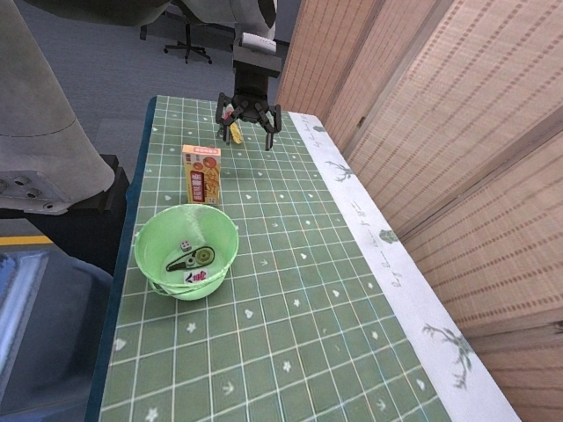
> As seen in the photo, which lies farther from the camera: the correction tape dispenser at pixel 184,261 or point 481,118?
point 481,118
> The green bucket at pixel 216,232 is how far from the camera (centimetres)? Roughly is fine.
41 cm
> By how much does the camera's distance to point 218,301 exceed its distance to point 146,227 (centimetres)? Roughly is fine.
6 cm
